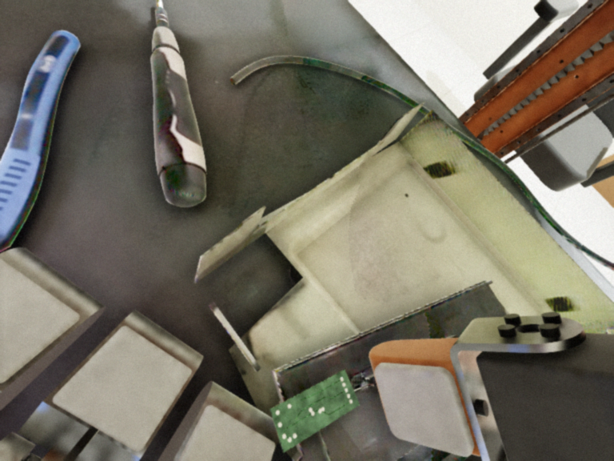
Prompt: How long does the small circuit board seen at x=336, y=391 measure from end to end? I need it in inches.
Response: 1.3 inches

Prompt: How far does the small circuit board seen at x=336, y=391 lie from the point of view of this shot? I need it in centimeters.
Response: 10.6 centimeters

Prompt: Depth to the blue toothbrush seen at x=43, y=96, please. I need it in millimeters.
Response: 129 millimeters

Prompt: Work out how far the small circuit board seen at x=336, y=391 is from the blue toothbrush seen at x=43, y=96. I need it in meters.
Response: 0.181 meters

